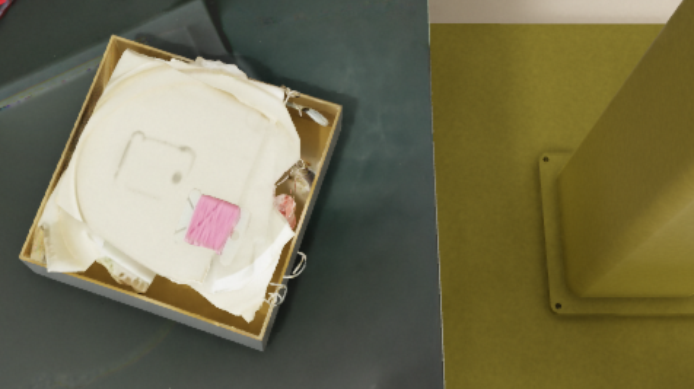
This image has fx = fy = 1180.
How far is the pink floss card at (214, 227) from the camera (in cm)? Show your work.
Physical size ≈ 4.1 cm
Edge pixels: (182, 215), (243, 239)
Size in pixels = √((243 - 182)² + (239 - 215)²) = 66 px
Distance from the camera = focal length × physical size / size in pixels = 1180 × 4.1 / 66 = 73.3 cm
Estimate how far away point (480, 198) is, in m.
1.301
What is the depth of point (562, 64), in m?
1.364
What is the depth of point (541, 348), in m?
1.240
